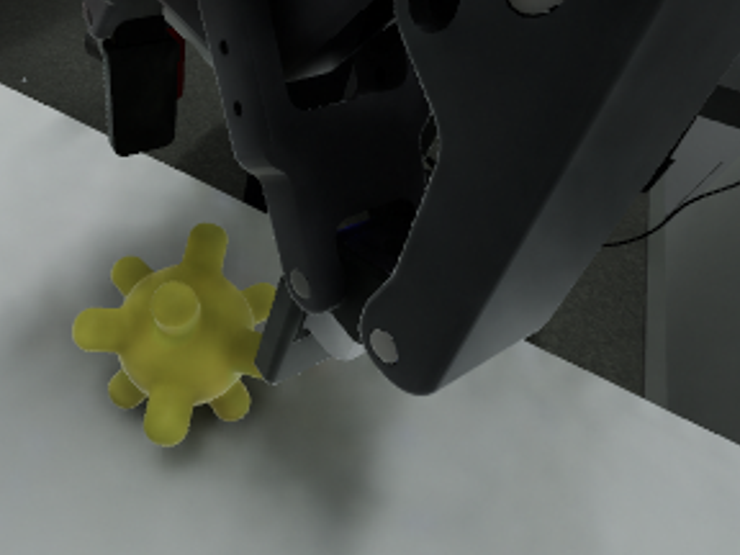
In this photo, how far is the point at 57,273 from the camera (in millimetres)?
204

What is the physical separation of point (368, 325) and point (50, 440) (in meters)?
0.154

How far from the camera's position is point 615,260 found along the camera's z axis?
141.6cm

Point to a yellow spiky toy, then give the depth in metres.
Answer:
(170,343), 0.152 metres

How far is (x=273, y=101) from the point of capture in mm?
72

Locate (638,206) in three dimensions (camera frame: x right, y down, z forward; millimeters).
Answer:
(639, -199, 1595)

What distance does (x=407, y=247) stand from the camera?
2.58 inches

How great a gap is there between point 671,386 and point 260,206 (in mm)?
951

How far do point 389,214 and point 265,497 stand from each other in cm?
13.1

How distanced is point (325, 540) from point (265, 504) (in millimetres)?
22

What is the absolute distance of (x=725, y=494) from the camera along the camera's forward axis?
0.256 m

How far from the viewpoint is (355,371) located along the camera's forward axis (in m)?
0.230

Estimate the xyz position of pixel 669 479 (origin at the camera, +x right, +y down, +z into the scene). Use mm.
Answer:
(106, 77, 251)

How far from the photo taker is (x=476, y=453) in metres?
0.227

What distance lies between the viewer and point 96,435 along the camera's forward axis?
0.173 meters
